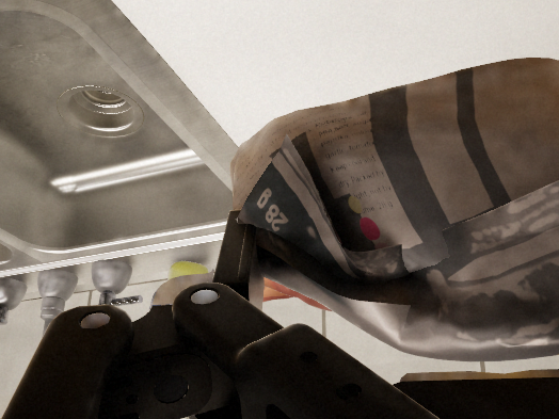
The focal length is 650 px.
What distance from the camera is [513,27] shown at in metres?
0.534

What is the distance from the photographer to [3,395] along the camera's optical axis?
105.9cm

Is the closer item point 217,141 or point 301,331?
point 301,331

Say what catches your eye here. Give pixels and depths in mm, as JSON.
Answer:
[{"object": "faucet handle", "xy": [107, 295], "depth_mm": 950}, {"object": "sachet", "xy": [507, 164], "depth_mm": 128}]

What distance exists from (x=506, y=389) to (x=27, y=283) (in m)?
1.053

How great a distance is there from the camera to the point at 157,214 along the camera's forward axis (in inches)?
36.33

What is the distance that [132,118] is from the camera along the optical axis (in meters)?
0.890

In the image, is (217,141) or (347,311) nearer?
(347,311)

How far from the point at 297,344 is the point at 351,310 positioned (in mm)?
45

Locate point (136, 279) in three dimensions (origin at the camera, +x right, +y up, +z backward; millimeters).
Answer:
(-229, -112, -1043)

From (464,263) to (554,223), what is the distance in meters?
0.019

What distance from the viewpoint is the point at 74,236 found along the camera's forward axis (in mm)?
968

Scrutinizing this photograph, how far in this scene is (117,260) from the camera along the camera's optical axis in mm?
960

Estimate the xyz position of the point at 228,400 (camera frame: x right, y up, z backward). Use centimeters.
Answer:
(-0.9, -3.5, -11.9)

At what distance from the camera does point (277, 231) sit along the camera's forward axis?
14.5cm

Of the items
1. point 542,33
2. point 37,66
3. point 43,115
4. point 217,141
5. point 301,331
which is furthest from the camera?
point 43,115

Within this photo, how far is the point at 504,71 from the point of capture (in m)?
0.140

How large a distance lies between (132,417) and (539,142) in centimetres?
9.1
